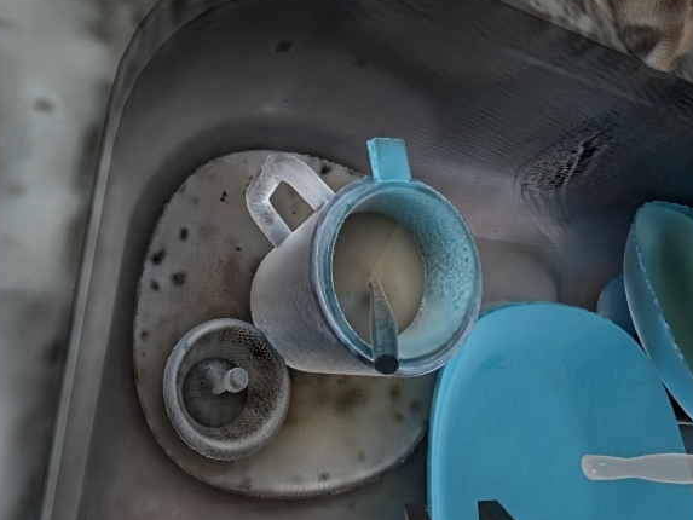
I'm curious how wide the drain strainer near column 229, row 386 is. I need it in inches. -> 2.3 in
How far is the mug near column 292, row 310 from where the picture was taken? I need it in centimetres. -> 18.5 cm
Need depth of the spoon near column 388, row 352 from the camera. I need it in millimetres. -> 149 mm
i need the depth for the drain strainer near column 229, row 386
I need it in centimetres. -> 20.1 cm
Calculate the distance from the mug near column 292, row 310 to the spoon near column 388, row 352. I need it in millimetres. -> 51 mm
